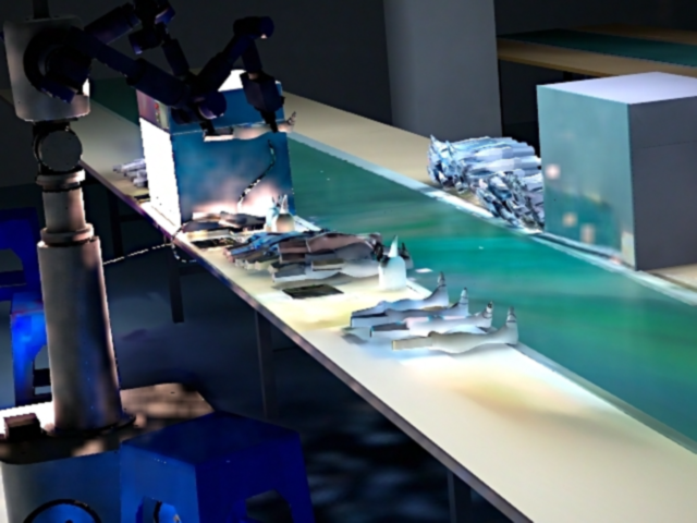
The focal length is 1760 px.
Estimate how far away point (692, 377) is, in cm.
320.0
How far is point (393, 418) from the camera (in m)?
3.14
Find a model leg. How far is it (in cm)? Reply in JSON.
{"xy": [227, 134], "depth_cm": 466.5}
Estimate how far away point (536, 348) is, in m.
3.48
